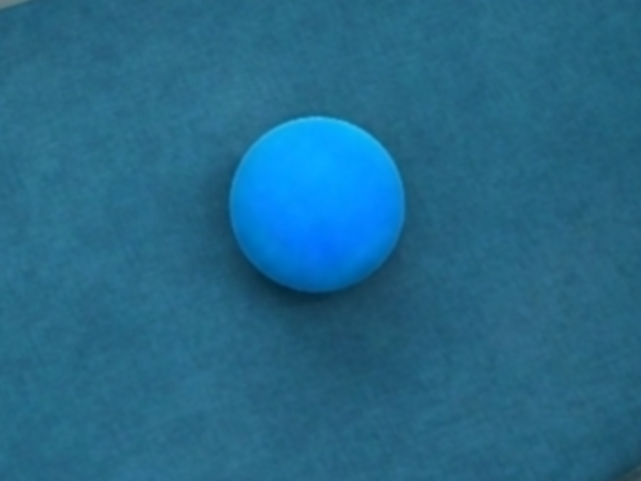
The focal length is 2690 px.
Query: Give me the depth of the blue ball at [341, 214].
Result: 951 mm.
Query: I'd like the distance from the camera to the spot at [142, 398].
Result: 975 mm.
Query: Kindly provide the distance between the spot at [468, 146] and the blue ball at [341, 214].
Result: 98 mm.
Query: how far the spot at [523, 456] from the spot at [142, 398]
Result: 138 mm.
Query: Tell me how far into the scene the spot at [468, 146] sits, measured from the camera.
Result: 1031 mm.
Query: Find the distance between the spot at [426, 231] and the camera.
Result: 1012 mm.
